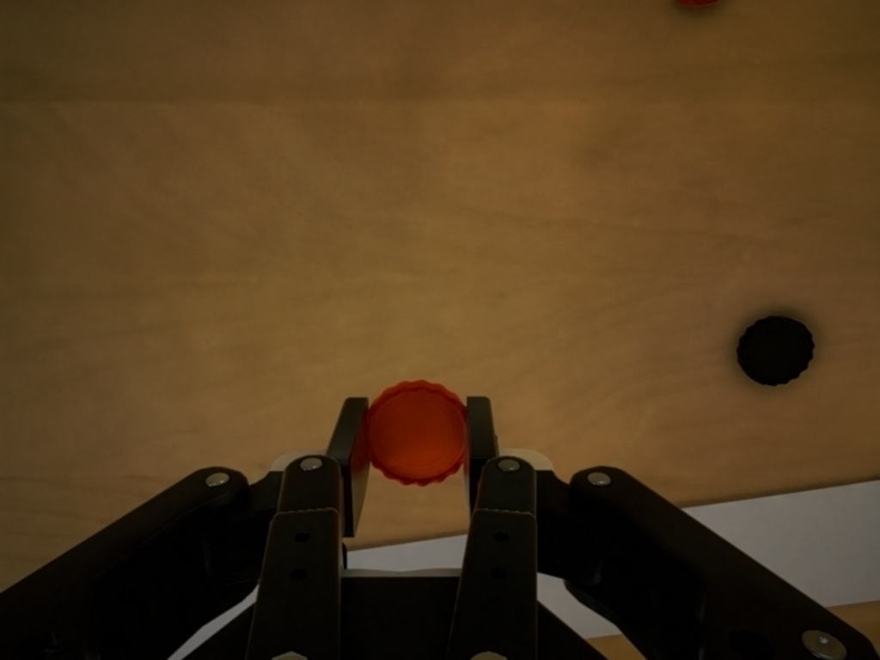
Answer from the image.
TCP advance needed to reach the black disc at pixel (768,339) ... 8.9 cm.
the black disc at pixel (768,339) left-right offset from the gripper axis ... 14.9 cm to the right.
